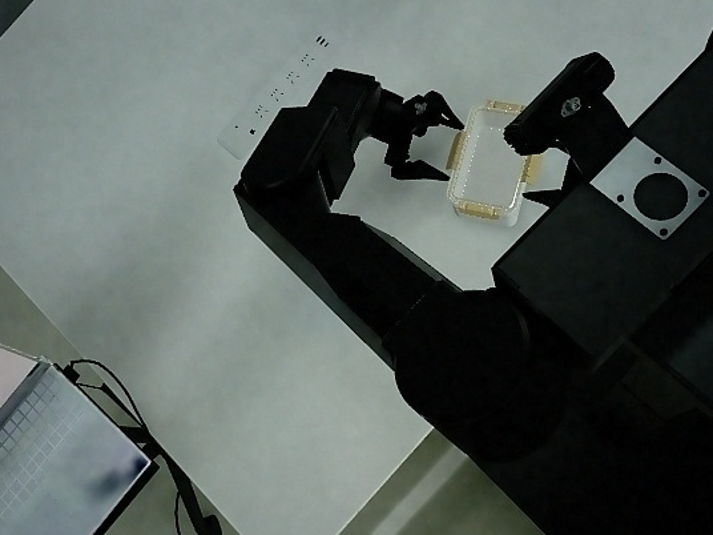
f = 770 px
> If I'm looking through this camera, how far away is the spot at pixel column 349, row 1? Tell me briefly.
1.42 metres.
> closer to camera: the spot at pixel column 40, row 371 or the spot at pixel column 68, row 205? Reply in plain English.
The spot at pixel column 40, row 371, by the look of it.
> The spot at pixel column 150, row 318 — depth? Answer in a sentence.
The depth is 1.34 metres.
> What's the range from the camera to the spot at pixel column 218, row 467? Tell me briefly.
About 1.25 metres from the camera.
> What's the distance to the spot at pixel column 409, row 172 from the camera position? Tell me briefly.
1.18 metres, roughly.
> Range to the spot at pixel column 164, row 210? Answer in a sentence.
The depth is 1.39 metres.
